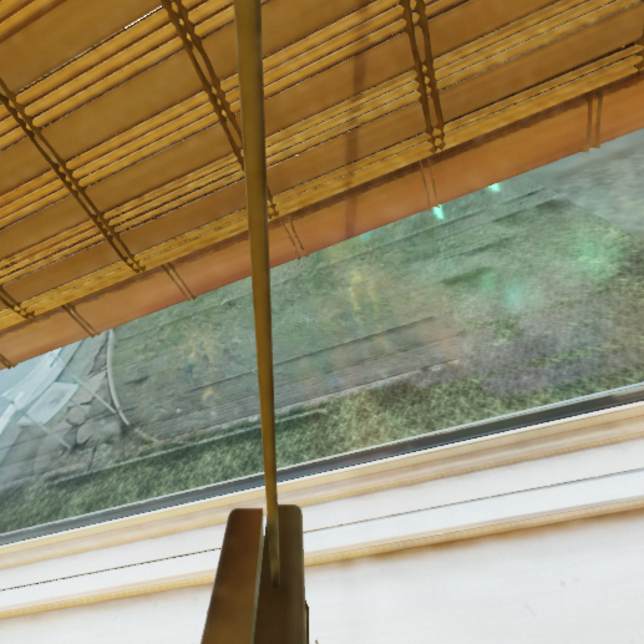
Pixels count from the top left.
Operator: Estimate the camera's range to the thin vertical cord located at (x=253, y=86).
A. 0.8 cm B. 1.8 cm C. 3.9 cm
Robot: B
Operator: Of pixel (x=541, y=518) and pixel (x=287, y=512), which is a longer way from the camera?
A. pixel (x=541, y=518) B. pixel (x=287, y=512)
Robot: A
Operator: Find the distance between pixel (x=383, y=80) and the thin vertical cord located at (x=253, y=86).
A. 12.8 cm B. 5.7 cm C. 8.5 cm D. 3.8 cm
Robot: C
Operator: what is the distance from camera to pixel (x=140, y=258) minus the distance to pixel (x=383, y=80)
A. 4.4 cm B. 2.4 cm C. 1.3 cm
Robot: B
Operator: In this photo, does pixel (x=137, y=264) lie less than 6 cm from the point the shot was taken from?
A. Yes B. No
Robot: B
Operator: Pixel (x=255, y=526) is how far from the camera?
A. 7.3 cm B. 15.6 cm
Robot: A
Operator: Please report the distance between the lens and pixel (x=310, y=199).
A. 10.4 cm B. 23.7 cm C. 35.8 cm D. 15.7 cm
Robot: A
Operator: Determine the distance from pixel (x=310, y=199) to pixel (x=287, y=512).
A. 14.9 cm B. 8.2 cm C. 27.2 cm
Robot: B
